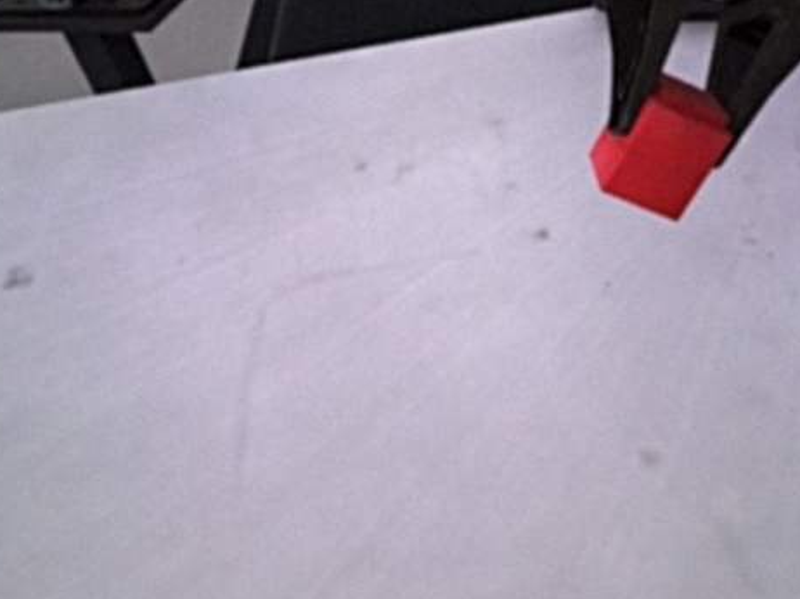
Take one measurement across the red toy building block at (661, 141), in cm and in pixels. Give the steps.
Actual size ≈ 4.9 cm
Opposite edges: (624, 200), (697, 87)
Size in pixels = √((697 − 624)² + (200 − 87)²) = 135 px
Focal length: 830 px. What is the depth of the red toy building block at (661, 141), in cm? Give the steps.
Depth = focal length × actual size ÷ size in pixels = 830 × 4.9 ÷ 135 = 30.1 cm
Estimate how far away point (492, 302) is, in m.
0.447
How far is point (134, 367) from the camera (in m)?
0.455
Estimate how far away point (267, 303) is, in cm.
47.5
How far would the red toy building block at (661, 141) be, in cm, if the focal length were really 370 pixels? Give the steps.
Depth = focal length × actual size ÷ size in pixels = 370 × 4.9 ÷ 135 = 13.4 cm
